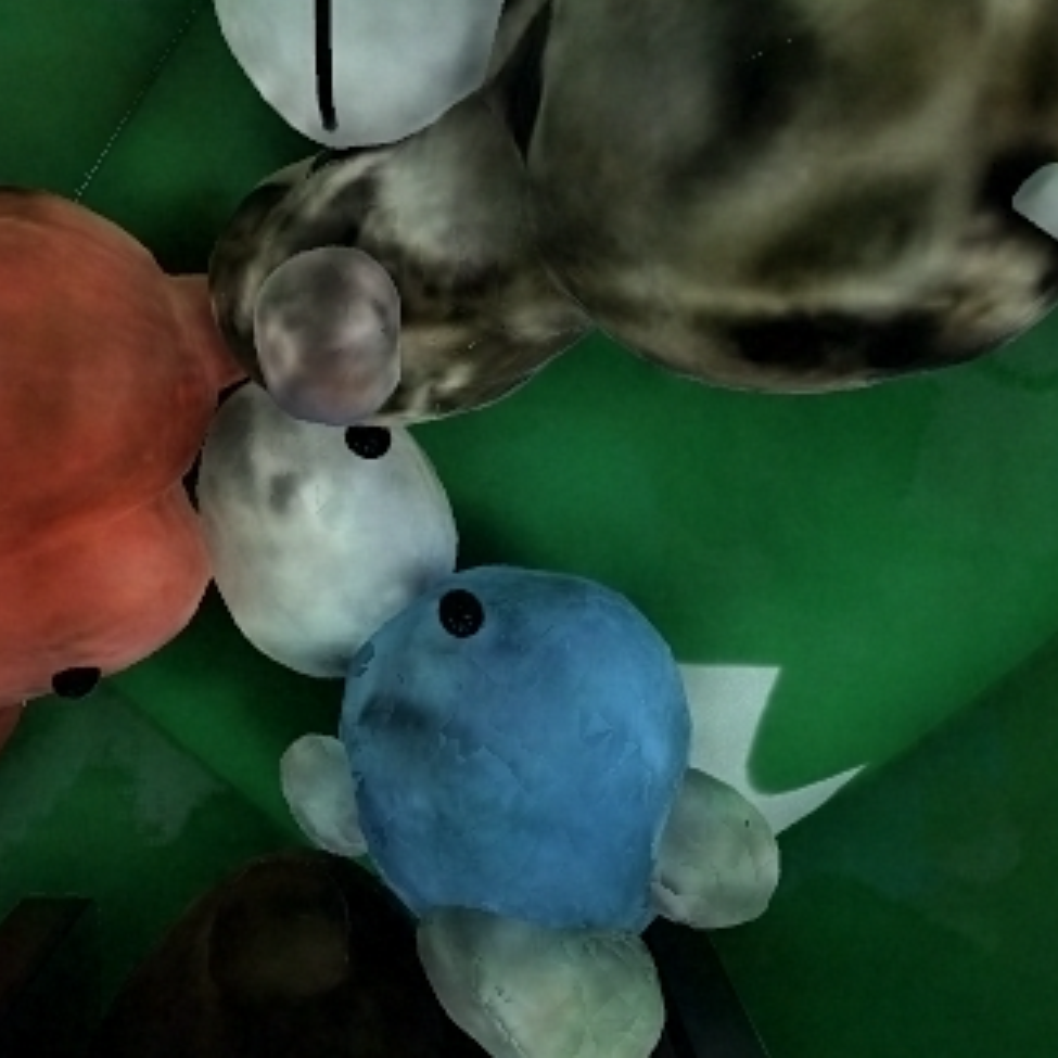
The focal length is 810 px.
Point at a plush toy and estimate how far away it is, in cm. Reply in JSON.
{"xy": [467, 750], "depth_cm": 5.7}
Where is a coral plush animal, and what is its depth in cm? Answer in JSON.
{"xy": [34, 431], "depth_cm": 6.0}
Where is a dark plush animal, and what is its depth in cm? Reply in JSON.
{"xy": [835, 63], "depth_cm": 3.3}
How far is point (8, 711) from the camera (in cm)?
8.9
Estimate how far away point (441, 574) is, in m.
0.07
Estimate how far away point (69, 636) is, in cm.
6.9
